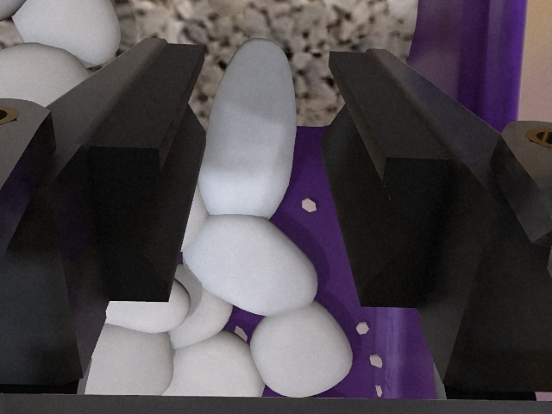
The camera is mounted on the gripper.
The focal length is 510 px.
Depth of the point at 254,145 from the viewer? Roughly is fine.
0.12 m
Need to know the nearer one: the long white pebble near 250,84 or the point at 365,411.
The point at 365,411
I need to know which is nearer the camera, the point at 87,7 or the point at 319,94.
The point at 87,7
As seen in the photo, which lies farther from the camera: the point at 198,349 or the point at 228,67?
The point at 198,349
So how far is the long white pebble near 250,84 from the point at 87,7? Roughly is fine.
0.04 m
What's the range from the camera to the point at 99,332? Roughly is fine.
0.06 m
